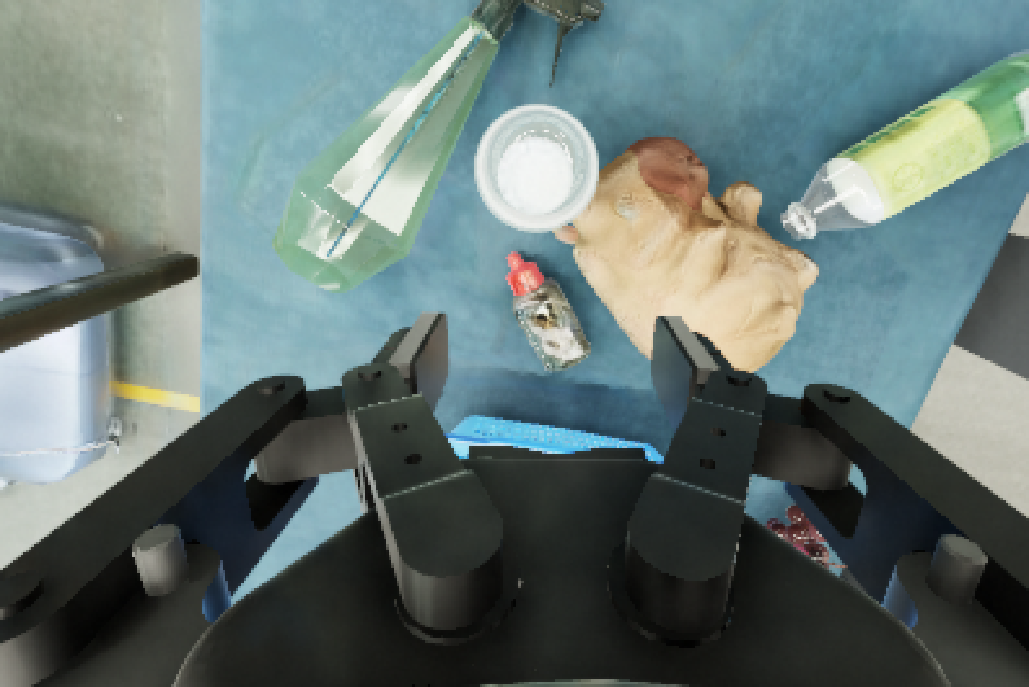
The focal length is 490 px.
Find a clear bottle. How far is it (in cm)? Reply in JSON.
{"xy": [952, 143], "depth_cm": 35.8}
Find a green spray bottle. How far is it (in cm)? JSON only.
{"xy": [333, 232], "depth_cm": 35.4}
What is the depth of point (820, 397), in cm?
10.1
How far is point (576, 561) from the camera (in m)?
0.06
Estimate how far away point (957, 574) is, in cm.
6.4
